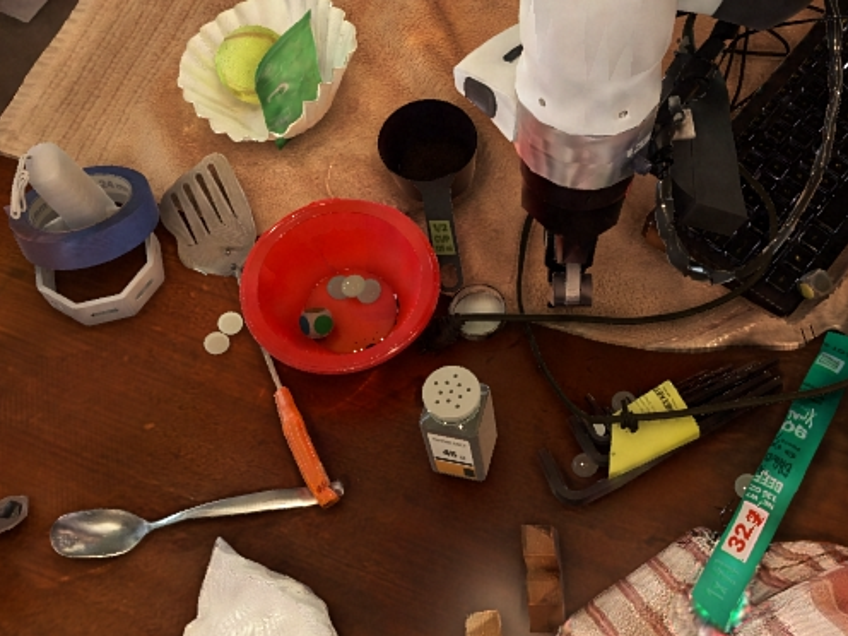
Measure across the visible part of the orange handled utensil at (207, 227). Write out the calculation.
Real size ≈ 6.7 cm
Edges: (177, 242), (251, 207)
Size in pixels = √((251 - 177)² + (242 - 207)²) = 82 px
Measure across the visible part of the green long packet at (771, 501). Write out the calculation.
Real size ≈ 3.1 cm
Edges: (747, 488), (786, 509)
Size in pixels = √((786 - 747)² + (509 - 488)²) = 44 px
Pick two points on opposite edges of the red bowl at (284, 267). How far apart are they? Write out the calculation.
Real size ≈ 14.9 cm
Edges: (249, 331), (428, 241)
Size in pixels = √((428 - 249)² + (331 - 241)²) = 200 px
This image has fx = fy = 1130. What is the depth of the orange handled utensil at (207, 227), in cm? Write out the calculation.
Distance from the camera = focal length · real size / size in pixels = 1130 · 6.7 / 82 = 92.3 cm
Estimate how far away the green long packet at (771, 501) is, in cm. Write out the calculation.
Distance from the camera = focal length · real size / size in pixels = 1130 · 3.1 / 44 = 79.6 cm
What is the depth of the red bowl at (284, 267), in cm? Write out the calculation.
Distance from the camera = focal length · real size / size in pixels = 1130 · 14.9 / 200 = 84.2 cm
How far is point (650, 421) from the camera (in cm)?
82.4
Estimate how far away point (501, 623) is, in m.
0.787
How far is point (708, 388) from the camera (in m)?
0.839
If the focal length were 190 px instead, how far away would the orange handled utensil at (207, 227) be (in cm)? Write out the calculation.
Distance from the camera = focal length · real size / size in pixels = 190 · 6.7 / 82 = 15.5 cm
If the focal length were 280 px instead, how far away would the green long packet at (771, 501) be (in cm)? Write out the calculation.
Distance from the camera = focal length · real size / size in pixels = 280 · 3.1 / 44 = 19.7 cm
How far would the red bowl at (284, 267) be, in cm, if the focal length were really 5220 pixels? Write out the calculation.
Distance from the camera = focal length · real size / size in pixels = 5220 · 14.9 / 200 = 388.9 cm
